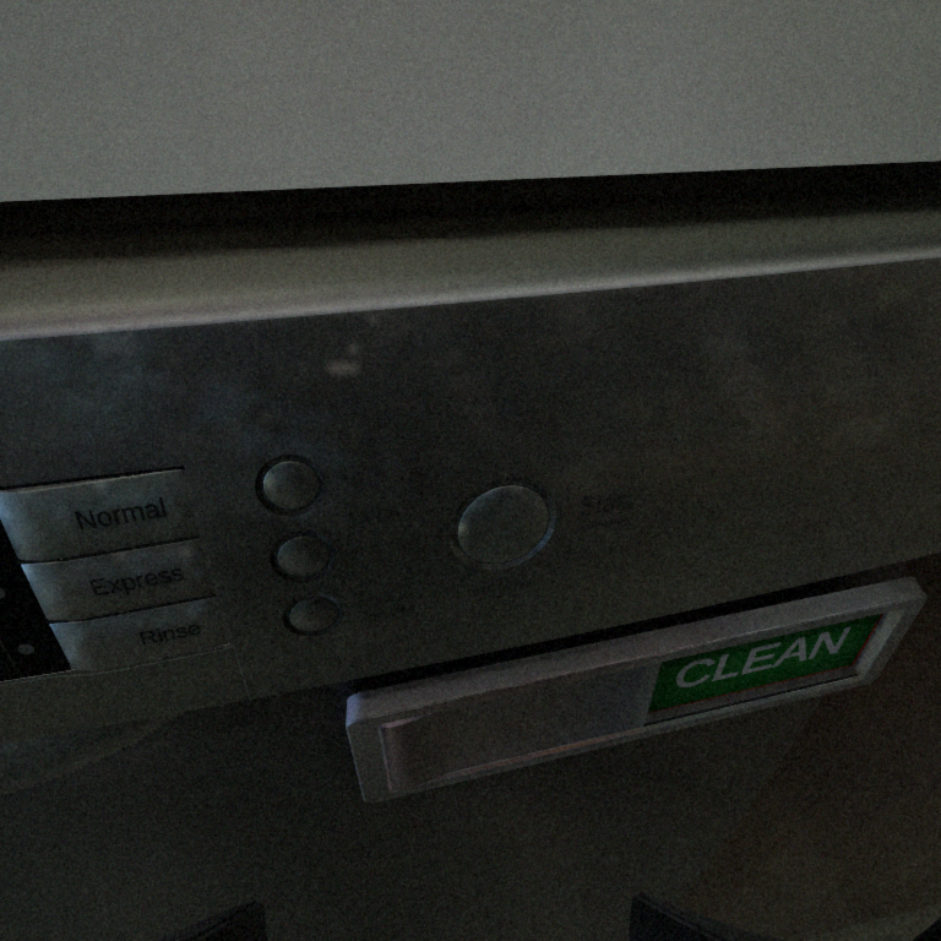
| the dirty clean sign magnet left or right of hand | right |
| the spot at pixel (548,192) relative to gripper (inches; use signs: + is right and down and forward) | (0.9, -5.5, 2.2) |
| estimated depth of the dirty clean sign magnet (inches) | 8.1 |
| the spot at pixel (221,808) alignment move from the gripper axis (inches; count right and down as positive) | (-2.8, 1.4) |
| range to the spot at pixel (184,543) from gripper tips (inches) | 3.6 |
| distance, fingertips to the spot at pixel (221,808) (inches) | 4.1 |
